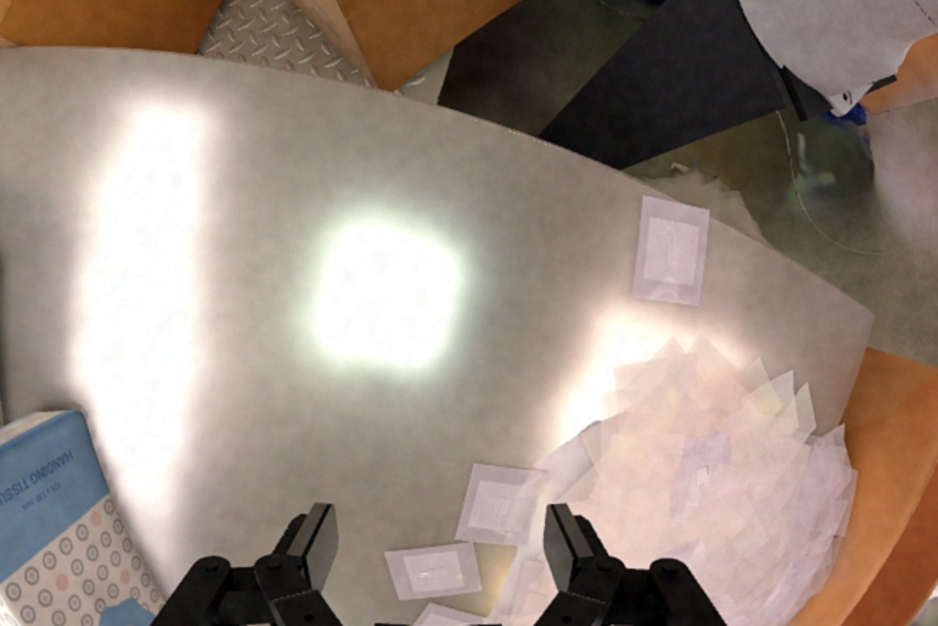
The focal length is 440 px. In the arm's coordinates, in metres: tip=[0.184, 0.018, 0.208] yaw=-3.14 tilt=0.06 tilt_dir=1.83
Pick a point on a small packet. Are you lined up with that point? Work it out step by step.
Small packet: pixel (461, 572)
Going straight down, the gripper lands at: (439, 410)
Gap right in the image ≈ 0.016 m
Gap up in the image ≈ -0.132 m
Image right, in the arm's axes = (cos(yaw), sin(yaw)) = (cos(-3.14), sin(-3.14)) = (-1.000, -0.002)
Image up, in the arm's axes = (-sin(yaw), cos(yaw)) = (0.002, -1.000)
Move = gap right × image right + gap up × image up = 0.016 × (-1.000, -0.002) + (-0.132) × (0.002, -1.000) = (-0.016, 0.132) m
Goal = tip + move = (0.184, 0.018) + (-0.016, 0.132) = (0.168, 0.150) m
Distance to move = √((-0.016)² + 0.132²) = 0.133 m
Lined up (within 0.02 m)? 0.133 ≥ 0.02, so no
